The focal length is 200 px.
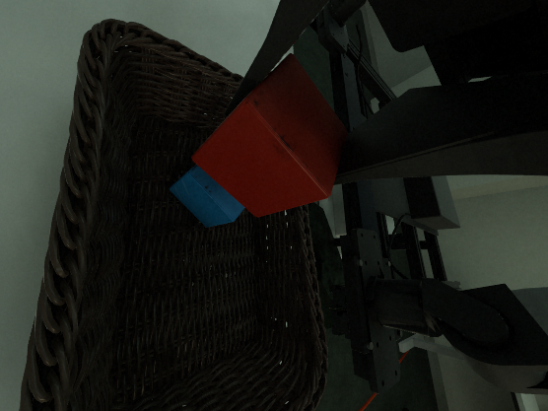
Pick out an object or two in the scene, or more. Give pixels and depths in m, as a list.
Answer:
- dark brown wicker basket (86, 368): 0.099 m
- red cube (267, 157): 0.077 m

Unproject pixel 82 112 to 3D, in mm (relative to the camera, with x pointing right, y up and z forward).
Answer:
(-106, 51, 98)

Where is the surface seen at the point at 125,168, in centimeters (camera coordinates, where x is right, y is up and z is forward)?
(-11.6, 3.0, 14.4)

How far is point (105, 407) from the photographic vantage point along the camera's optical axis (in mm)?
122

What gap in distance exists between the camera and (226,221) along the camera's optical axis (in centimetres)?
15.6

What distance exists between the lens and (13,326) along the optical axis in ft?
0.43

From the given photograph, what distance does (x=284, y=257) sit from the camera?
0.727 feet

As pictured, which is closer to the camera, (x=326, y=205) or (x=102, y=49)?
(x=102, y=49)

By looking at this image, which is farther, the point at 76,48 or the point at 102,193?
the point at 76,48

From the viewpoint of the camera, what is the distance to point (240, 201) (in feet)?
0.36

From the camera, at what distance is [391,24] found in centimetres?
8.7

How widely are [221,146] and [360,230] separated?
0.29m

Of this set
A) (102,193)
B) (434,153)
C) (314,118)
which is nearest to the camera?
(434,153)

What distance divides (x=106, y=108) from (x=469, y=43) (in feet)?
0.61

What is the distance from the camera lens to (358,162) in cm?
8.8

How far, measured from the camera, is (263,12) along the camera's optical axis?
1.344 feet

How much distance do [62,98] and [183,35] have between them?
0.19 metres

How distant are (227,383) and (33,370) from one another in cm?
13.6
